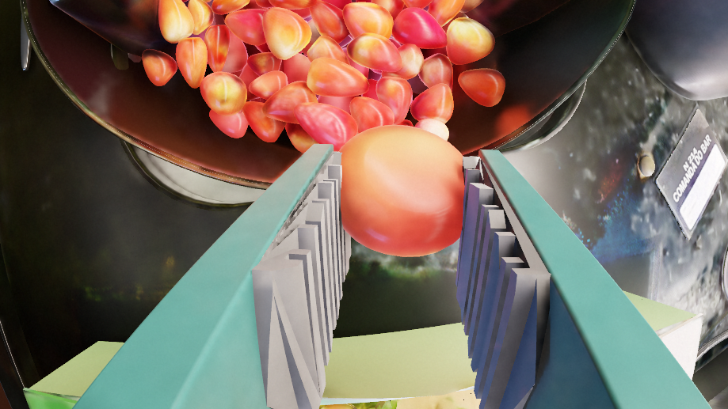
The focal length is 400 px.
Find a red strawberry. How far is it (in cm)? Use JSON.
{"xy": [425, 209], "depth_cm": 6.5}
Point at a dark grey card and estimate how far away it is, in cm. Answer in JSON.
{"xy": [689, 170], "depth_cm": 25.5}
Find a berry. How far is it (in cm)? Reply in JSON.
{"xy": [430, 37], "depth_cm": 20.9}
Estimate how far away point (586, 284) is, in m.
0.03
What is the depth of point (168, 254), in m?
0.18
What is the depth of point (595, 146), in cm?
23.6
